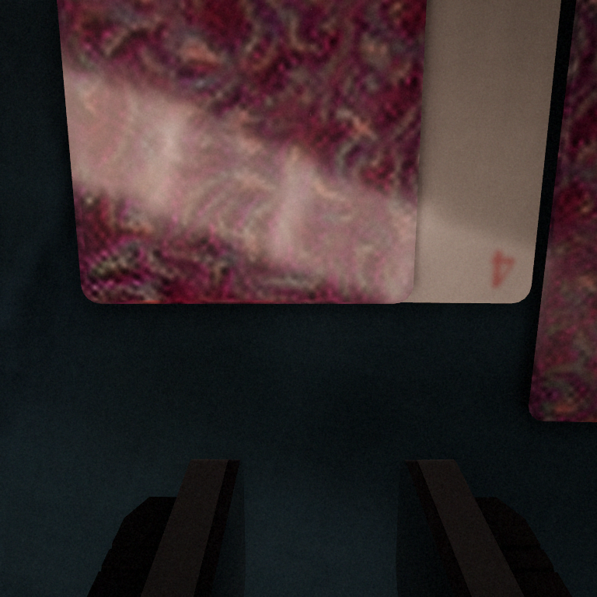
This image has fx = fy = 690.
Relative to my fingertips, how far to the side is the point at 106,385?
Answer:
Left by 38 mm
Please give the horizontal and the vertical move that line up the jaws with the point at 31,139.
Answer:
Left by 48 mm and up by 51 mm
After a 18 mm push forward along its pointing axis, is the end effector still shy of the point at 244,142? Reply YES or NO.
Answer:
YES
